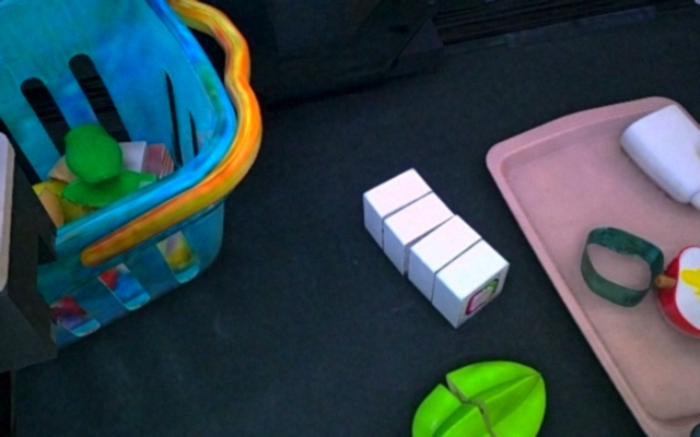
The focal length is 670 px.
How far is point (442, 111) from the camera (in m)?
0.491
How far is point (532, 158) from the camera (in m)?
0.457
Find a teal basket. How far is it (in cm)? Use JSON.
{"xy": [125, 42], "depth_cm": 41.1}
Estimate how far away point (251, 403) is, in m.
0.375
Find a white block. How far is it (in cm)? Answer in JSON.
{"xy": [485, 272], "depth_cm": 37.1}
